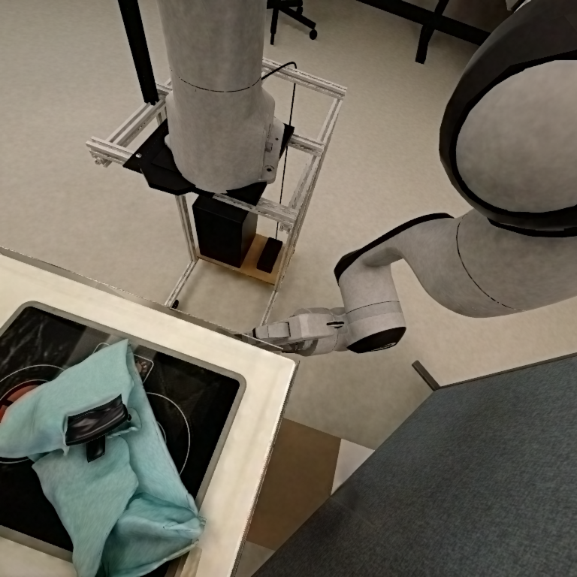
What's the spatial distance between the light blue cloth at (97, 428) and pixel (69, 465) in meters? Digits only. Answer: 0.045
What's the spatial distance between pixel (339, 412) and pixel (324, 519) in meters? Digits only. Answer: 0.306
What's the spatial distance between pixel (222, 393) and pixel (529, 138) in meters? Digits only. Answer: 0.331
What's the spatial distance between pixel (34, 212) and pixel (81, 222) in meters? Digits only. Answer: 0.178
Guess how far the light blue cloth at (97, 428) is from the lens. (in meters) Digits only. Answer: 0.266
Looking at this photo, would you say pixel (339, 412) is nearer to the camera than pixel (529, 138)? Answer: No
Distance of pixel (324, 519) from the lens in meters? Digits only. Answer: 0.773
